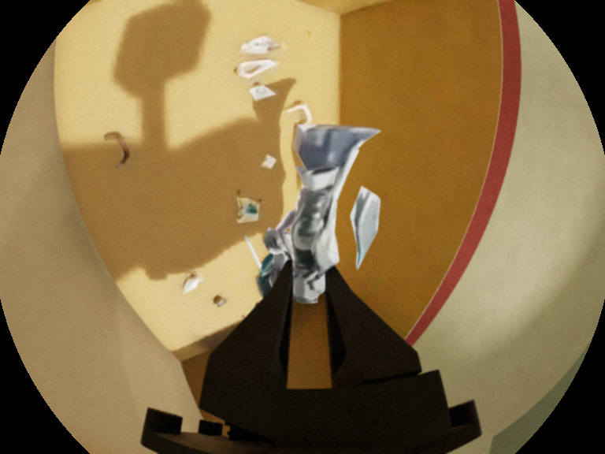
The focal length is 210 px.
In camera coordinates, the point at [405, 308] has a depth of 151 millimetres.
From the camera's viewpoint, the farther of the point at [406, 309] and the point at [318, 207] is the point at [406, 309].
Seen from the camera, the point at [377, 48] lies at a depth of 98 millimetres.
